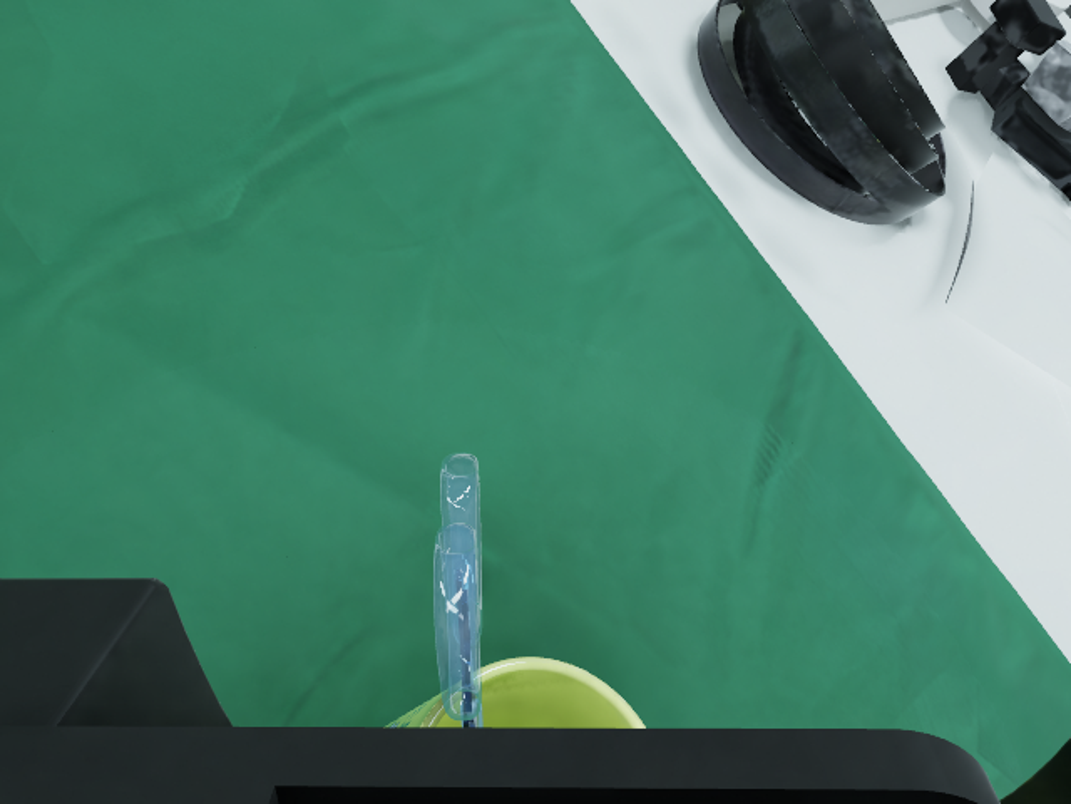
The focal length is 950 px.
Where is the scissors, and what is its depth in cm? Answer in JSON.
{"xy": [452, 585], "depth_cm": 19.9}
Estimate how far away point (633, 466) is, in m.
0.46
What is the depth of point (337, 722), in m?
0.33
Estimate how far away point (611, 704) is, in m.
0.28
